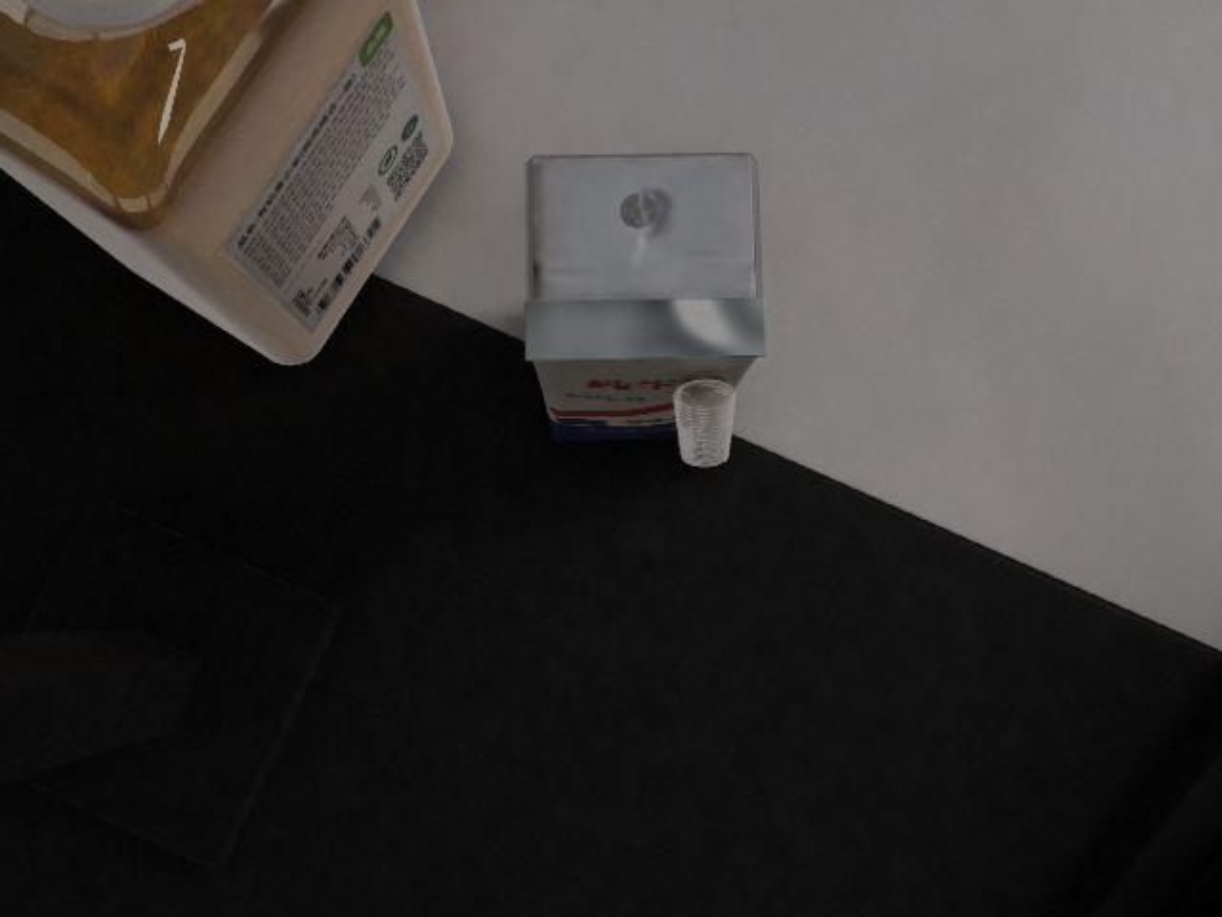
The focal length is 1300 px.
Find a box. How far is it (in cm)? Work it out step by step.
Pixel: (610, 310)
Edge pixels: (525, 298), (763, 294)
Size in the image = √((763 − 525)² + (298 − 294)²) = 238 px
Physical size ≈ 4.3 cm
Depth = focal length × physical size / size in the image = 1300 × 4.3 / 238 = 23.5 cm
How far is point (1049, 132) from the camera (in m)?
0.346
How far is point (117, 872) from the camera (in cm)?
32.3
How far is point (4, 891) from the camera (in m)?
0.322
